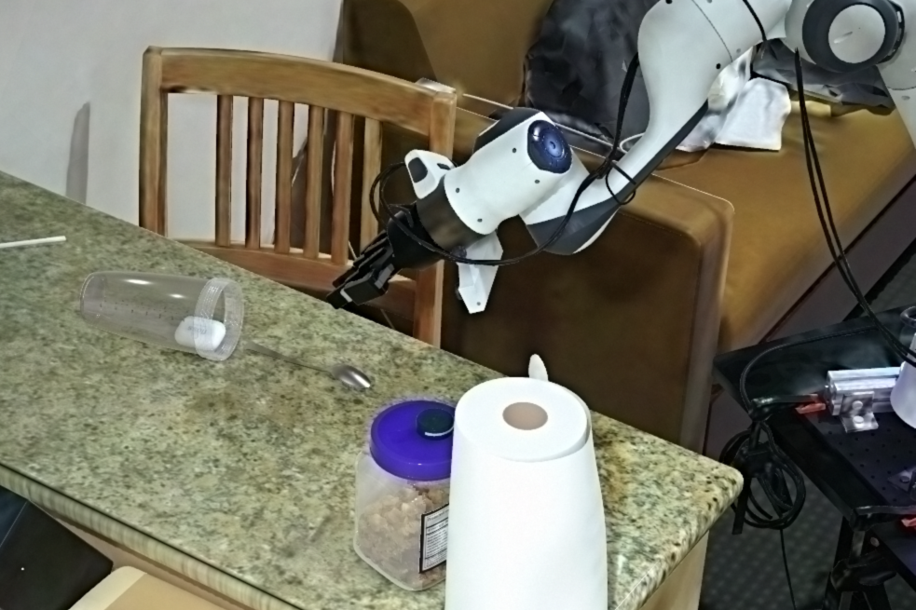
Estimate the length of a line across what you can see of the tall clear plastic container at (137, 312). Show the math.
Physical size: about 20.5 cm
Opposite edges: (79, 308), (243, 320)
Size in the image = sqrt((243 - 79)^2 + (320 - 308)^2) = 164 px
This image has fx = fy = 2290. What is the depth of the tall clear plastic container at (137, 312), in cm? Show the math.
Distance from the camera = focal length * physical size / size in the image = 2290 * 20.5 / 164 = 286.2 cm
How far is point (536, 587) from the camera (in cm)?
234.2
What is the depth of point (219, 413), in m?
2.766
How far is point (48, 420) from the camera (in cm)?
275.5
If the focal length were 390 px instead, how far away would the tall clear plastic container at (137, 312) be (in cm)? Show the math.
Distance from the camera = focal length * physical size / size in the image = 390 * 20.5 / 164 = 48.8 cm
